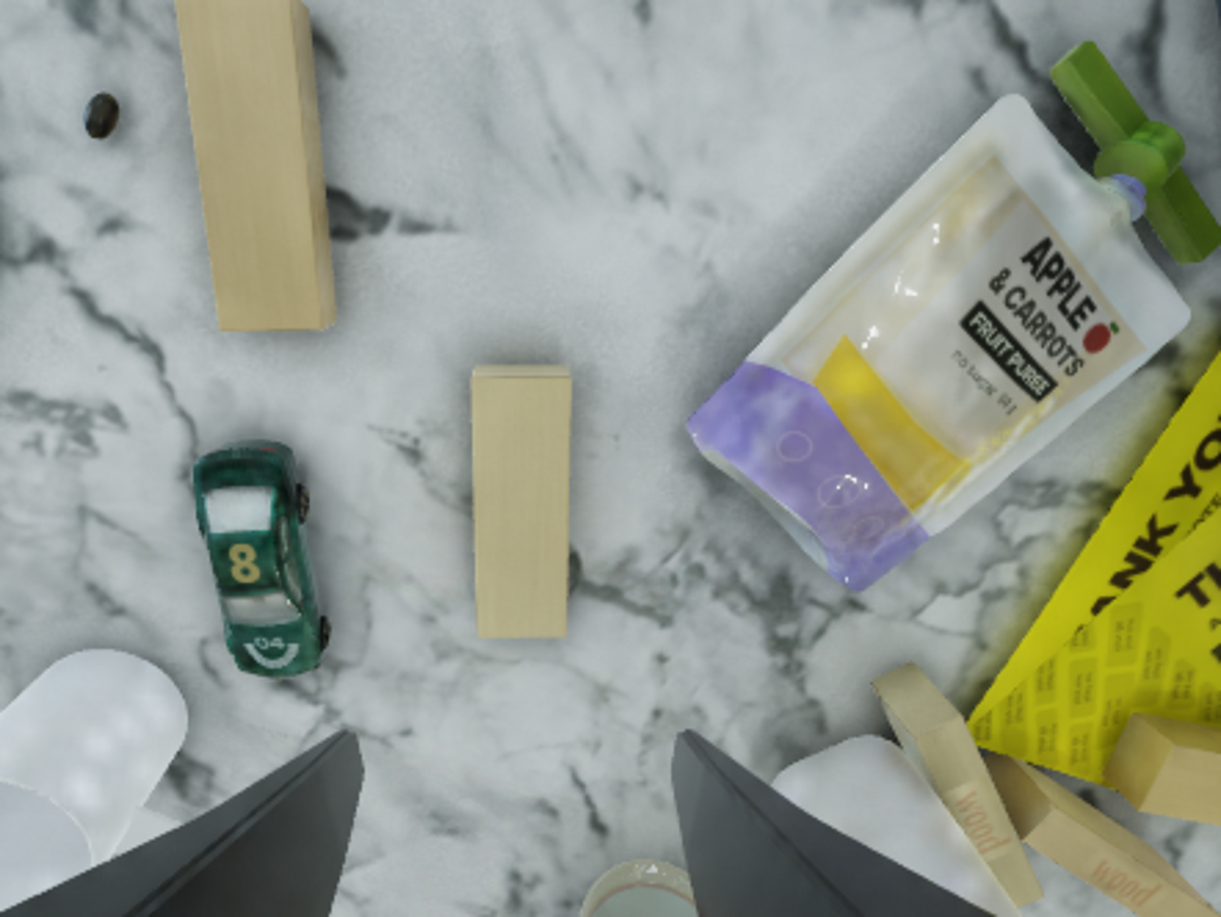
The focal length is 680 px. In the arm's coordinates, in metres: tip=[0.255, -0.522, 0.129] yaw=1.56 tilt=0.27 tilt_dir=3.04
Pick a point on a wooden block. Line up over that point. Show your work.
Wooden block: pixel (504, 526)
Where the gripper would land: (519, 547)
Error right in the picture: about -0.004 m
Error up in the picture: about 0.006 m
Picture right, in the arm's axes = (cos(yaw), sin(yaw)) = (cos(1.56), sin(1.56)) = (0.011, 1.000)
Picture up, in the arm's axes = (-sin(yaw), cos(yaw)) = (-1.000, 0.011)
Move = error right * picture right + error up * picture up = -0.004 * (0.011, 1.000) + 0.006 * (-1.000, 0.011) = (-0.006, -0.004) m
Target = tip + move = (0.255, -0.522) + (-0.006, -0.004) = (0.249, -0.526) m
Length of the move = sqrt((-0.006)^2 + (-0.004)^2) = 0.007 m
Lined up to begin with (within 0.02 m)? 0.007 < 0.02, so yes
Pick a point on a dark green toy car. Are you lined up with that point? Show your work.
Dark green toy car: pixel (274, 644)
Where the gripper would land: (519, 547)
Error right in the picture: about -0.069 m
Error up in the picture: about -0.031 m
Picture right, in the arm's axes = (cos(yaw), sin(yaw)) = (cos(1.56), sin(1.56)) = (0.011, 1.000)
Picture up, in the arm's axes = (-sin(yaw), cos(yaw)) = (-1.000, 0.011)
Move = error right * picture right + error up * picture up = -0.069 * (0.011, 1.000) + (-0.031) * (-1.000, 0.011) = (0.030, -0.069) m
Target = tip + move = (0.255, -0.522) + (0.030, -0.069) = (0.285, -0.591) m
Length of the move = sqrt(0.030^2 + (-0.069)^2) = 0.075 m
Lined up (within 0.02 m)? 0.075 >= 0.02, so no
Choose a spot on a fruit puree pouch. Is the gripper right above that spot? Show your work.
Fruit puree pouch: pixel (973, 252)
Where the gripper would land: (519, 547)
Error right in the picture: about 0.106 m
Error up in the picture: about 0.076 m
Picture right, in the arm's axes = (cos(yaw), sin(yaw)) = (cos(1.56), sin(1.56)) = (0.011, 1.000)
Picture up, in the arm's axes = (-sin(yaw), cos(yaw)) = (-1.000, 0.011)
Move = error right * picture right + error up * picture up = 0.106 * (0.011, 1.000) + 0.076 * (-1.000, 0.011) = (-0.075, 0.107) m
Target = tip + move = (0.255, -0.522) + (-0.075, 0.107) = (0.180, -0.415) m
Length of the move = sqrt((-0.075)^2 + 0.107^2) = 0.131 m
Lined up (within 0.02 m)? 0.131 >= 0.02, so no
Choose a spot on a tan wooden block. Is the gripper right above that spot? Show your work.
Tan wooden block: pixel (269, 142)
Where the gripper would land: (519, 547)
Error right in the picture: about -0.055 m
Error up in the picture: about 0.101 m
Picture right, in the arm's axes = (cos(yaw), sin(yaw)) = (cos(1.56), sin(1.56)) = (0.011, 1.000)
Picture up, in the arm's axes = (-sin(yaw), cos(yaw)) = (-1.000, 0.011)
Move = error right * picture right + error up * picture up = -0.055 * (0.011, 1.000) + 0.101 * (-1.000, 0.011) = (-0.102, -0.054) m
Target = tip + move = (0.255, -0.522) + (-0.102, -0.054) = (0.153, -0.576) m
Length of the move = sqrt((-0.102)^2 + (-0.054)^2) = 0.115 m
Lined up (within 0.02 m)? 0.115 >= 0.02, so no
